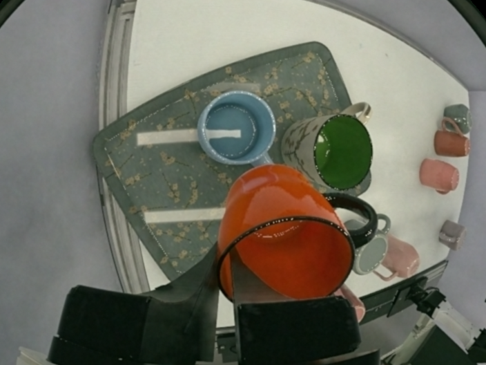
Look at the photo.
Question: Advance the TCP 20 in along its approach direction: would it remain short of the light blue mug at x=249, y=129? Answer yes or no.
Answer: No.

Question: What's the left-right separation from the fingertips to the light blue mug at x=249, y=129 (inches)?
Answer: Right: 1.2 in.

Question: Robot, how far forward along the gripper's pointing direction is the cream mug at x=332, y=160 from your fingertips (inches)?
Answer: 8.2 in.

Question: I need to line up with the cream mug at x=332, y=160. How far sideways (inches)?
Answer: Right: 7.0 in.

